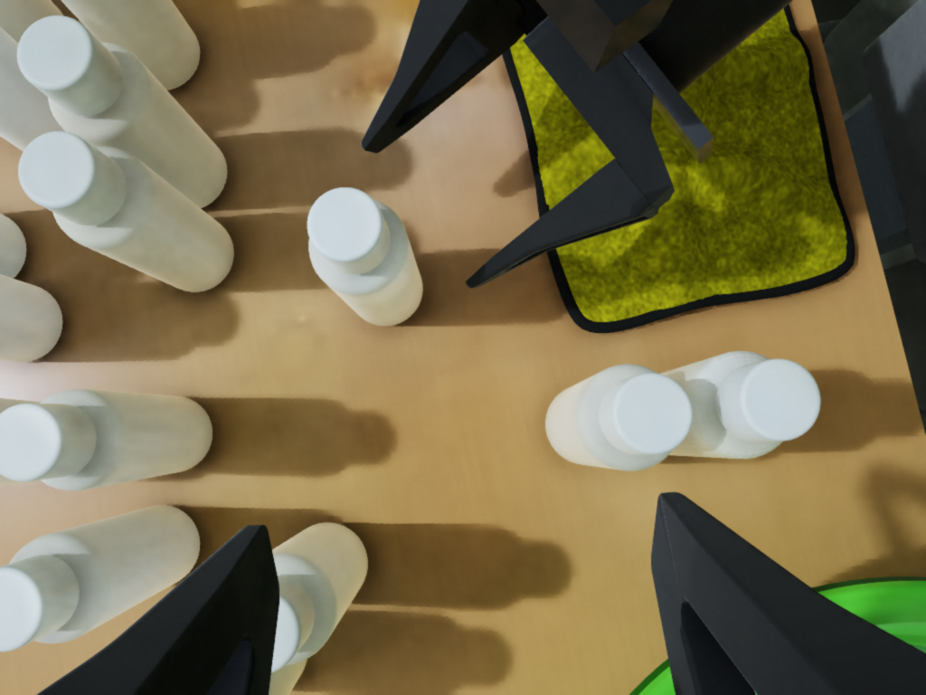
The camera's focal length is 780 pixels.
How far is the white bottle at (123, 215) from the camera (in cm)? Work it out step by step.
Real span ~ 3.7 cm
Endpoints: (106, 255), (146, 165)
Apparent span = sqrt((146 - 106)**2 + (255 - 165)**2) = 98 px
Distance from the camera = focal length * real span / apparent span = 780 * 3.7 / 98 = 29.4 cm
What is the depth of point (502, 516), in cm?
37.3
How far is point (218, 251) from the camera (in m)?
0.359
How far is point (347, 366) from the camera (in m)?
0.379
